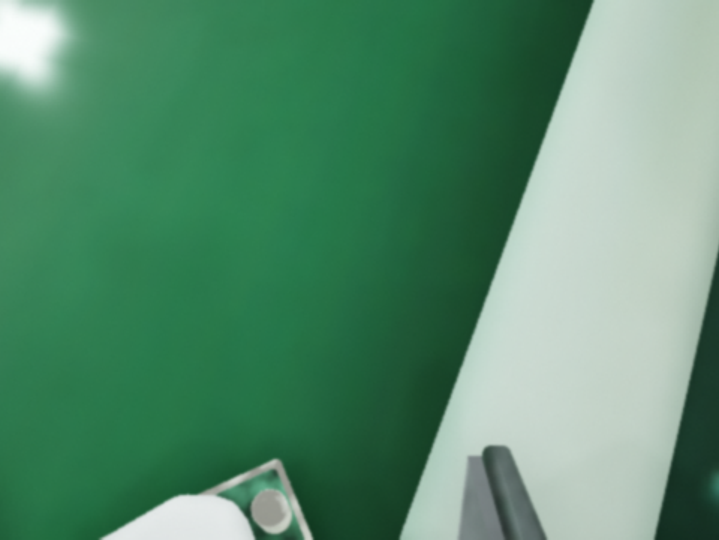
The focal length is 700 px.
[INFO] camera depth of the spot at pixel x=387, y=462 (m): 0.13
[INFO] measured depth of the spot at pixel x=110, y=17 (m): 0.17
[INFO] proximity winner the spot at pixel x=306, y=9 vs the spot at pixel x=352, y=227: spot at pixel x=352, y=227
[INFO] range to the spot at pixel x=478, y=131 (m): 0.16
